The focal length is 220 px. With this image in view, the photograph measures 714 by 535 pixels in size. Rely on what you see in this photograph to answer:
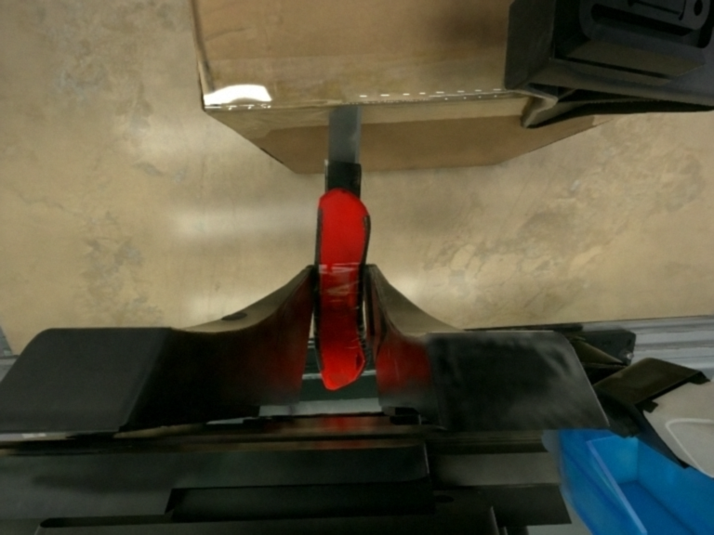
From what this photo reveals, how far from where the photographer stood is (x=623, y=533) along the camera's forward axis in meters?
0.303

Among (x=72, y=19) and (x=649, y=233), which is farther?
(x=649, y=233)

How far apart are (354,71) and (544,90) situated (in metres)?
0.085

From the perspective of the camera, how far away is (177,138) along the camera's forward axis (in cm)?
28.6

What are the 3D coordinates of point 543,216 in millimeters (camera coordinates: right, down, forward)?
(261, -71, 310)

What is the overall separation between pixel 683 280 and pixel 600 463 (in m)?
0.297

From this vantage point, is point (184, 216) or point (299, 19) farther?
point (184, 216)

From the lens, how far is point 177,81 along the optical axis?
0.272 meters

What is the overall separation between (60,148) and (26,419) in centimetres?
46.1

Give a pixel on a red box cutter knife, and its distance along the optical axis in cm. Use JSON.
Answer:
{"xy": [339, 345], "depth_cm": 15.4}

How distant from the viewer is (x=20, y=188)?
297 millimetres

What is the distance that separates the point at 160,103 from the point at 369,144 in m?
0.291

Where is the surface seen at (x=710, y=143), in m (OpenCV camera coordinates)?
(0.465, -0.163, 0.291)

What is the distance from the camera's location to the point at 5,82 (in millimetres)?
271

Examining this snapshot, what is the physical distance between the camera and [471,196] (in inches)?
11.95

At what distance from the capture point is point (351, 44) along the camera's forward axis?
0.360 feet

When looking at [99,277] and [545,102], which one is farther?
[99,277]

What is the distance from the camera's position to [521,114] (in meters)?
0.140
